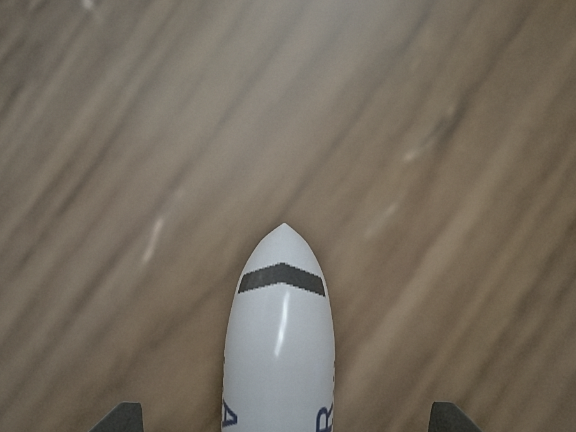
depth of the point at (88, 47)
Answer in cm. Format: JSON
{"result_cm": 14.5}
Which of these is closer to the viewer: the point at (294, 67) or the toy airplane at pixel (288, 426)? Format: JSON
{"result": "toy airplane at pixel (288, 426)"}
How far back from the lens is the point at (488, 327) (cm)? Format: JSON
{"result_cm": 14.3}
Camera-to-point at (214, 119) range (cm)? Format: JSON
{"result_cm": 14.4}
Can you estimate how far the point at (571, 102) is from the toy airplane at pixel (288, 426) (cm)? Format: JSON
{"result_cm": 7.8}
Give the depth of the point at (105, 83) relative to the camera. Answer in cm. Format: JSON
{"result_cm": 14.5}
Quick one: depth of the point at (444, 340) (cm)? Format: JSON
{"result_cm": 14.3}
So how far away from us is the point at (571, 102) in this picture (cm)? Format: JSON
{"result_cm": 14.4}
